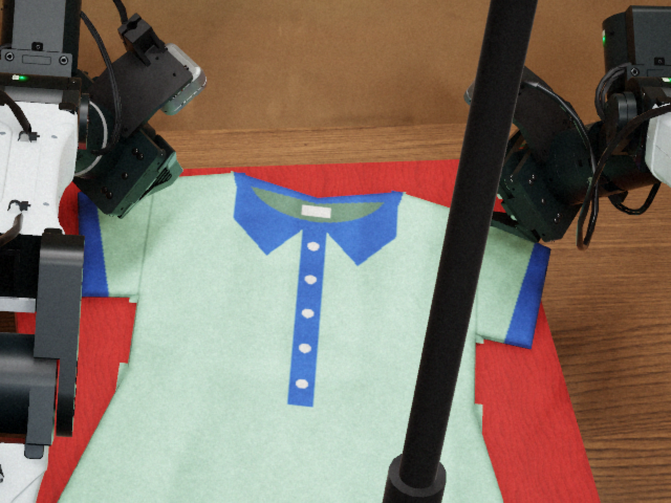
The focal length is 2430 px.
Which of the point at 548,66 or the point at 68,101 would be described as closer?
the point at 68,101

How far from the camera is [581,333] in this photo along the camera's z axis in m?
2.024

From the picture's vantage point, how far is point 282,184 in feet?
6.491

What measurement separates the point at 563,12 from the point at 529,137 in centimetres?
30.3

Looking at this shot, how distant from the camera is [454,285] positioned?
3.775 ft

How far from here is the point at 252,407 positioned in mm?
1808

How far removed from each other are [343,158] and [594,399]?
0.329m

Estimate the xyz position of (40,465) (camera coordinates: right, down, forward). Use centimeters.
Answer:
(-17.9, 13.0, 147.5)

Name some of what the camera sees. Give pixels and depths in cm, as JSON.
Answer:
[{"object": "board", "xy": [519, 430], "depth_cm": 182.9}]

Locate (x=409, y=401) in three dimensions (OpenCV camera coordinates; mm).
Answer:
(56, 113, 1829)

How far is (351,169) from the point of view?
2.000 m

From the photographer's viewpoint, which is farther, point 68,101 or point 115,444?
point 115,444

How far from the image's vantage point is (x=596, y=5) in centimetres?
210.1

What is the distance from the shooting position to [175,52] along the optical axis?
5.974 ft

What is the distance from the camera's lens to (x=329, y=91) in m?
2.128

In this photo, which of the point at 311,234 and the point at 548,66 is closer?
the point at 311,234

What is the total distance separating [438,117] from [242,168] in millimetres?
257

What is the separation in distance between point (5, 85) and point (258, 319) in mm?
317
